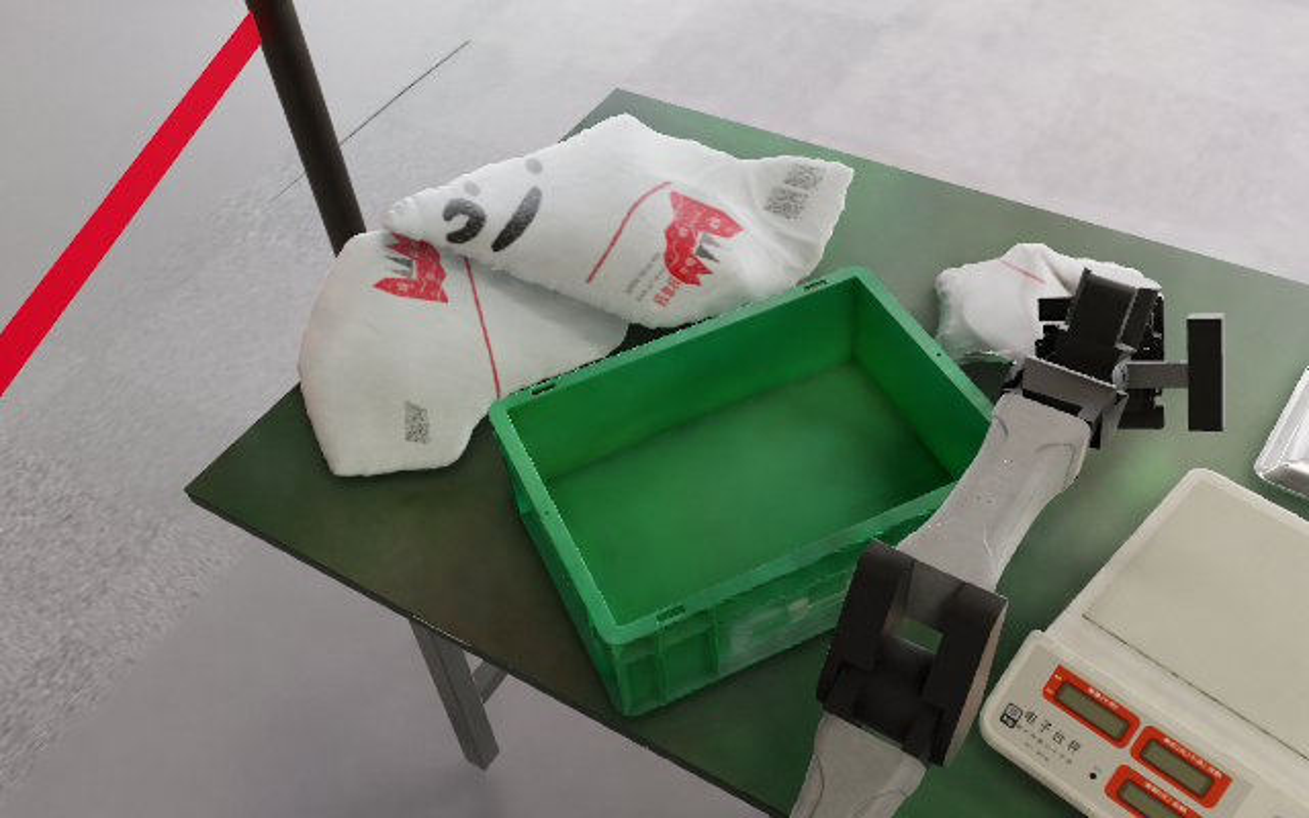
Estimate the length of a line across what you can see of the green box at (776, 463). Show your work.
Real span ≈ 40.8 cm
Endpoints: (546, 568), (967, 377)
Span in pixels = √((967 - 546)² + (568 - 377)²) = 462 px
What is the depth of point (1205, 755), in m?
0.886
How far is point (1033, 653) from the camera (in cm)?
95.8
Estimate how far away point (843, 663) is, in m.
0.788
